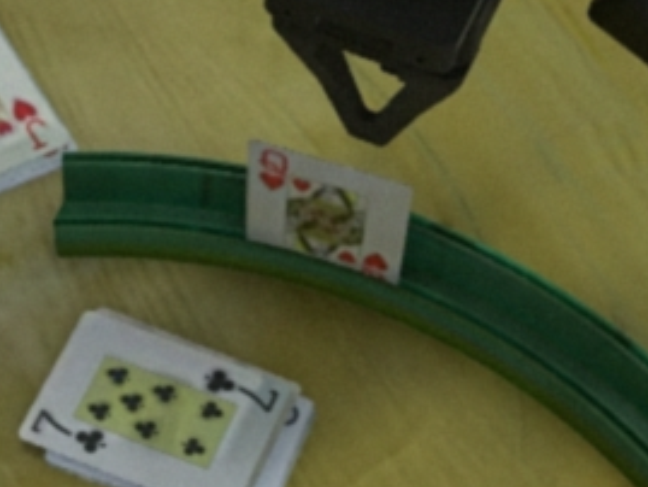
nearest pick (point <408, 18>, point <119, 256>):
point <408, 18>
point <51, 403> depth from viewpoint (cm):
79.0
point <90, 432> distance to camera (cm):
78.4
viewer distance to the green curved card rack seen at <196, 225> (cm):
83.1
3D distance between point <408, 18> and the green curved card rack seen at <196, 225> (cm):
20.1
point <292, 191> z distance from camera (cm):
78.9
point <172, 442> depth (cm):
78.5
